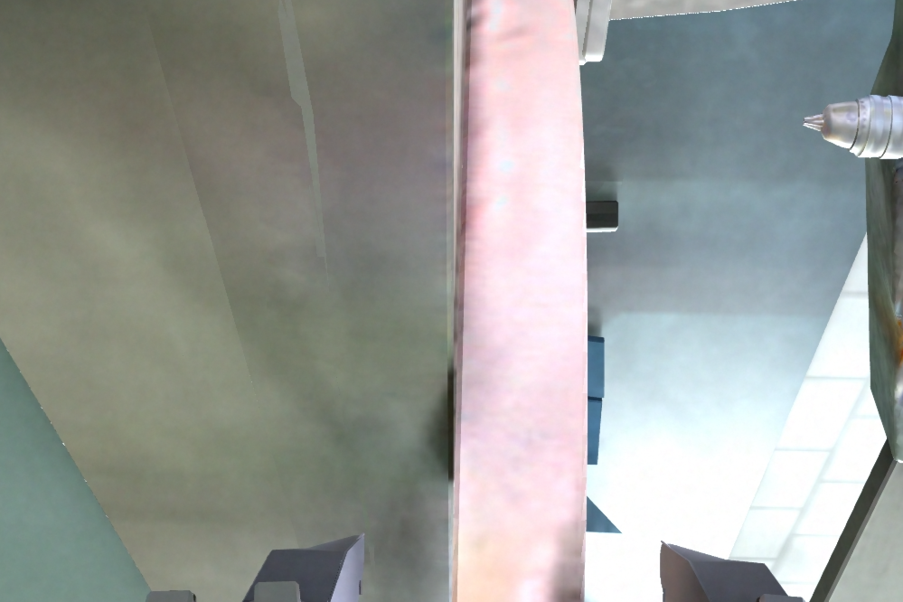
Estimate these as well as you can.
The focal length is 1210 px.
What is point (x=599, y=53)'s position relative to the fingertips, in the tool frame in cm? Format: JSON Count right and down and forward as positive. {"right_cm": 4.7, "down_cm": -12.4, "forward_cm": 31.4}
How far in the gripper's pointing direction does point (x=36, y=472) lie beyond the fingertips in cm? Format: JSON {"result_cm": 4.8}
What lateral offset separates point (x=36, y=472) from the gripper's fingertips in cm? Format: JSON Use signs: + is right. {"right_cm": -10.9}
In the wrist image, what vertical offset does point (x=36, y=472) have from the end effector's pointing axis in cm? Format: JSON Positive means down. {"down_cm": -0.2}
